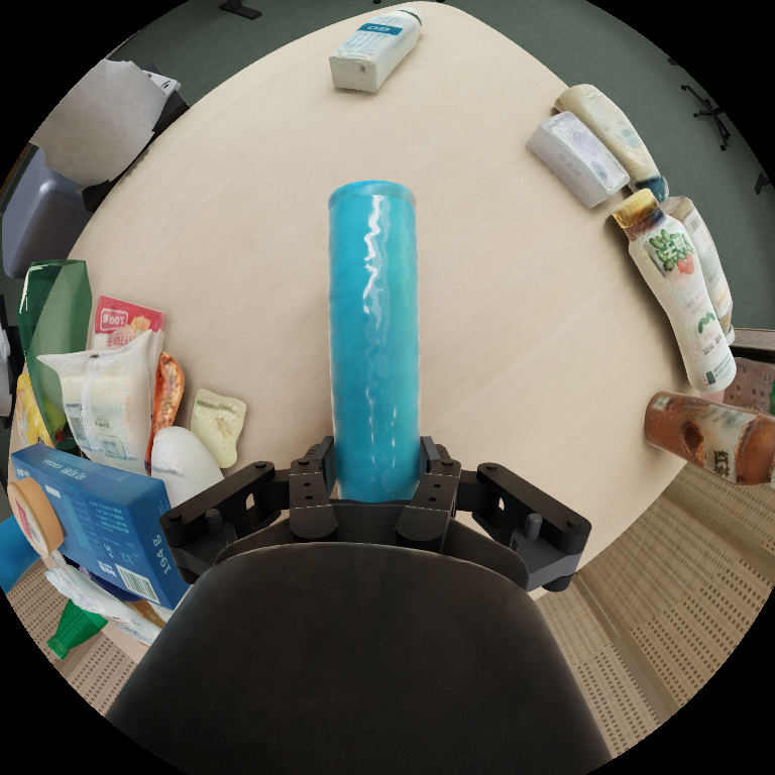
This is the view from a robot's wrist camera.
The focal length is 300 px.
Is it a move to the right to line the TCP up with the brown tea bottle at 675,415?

Yes.

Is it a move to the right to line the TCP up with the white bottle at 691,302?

Yes.

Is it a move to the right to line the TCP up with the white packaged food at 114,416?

No.

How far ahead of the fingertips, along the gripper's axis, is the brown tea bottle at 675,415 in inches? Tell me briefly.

Estimated 1.0 inches.

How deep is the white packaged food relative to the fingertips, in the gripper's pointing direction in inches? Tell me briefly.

Still 0.6 inches.

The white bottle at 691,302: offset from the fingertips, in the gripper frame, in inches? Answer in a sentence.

The gripper should go 10.6 inches to the right, 4.4 inches up and 0.4 inches forward.

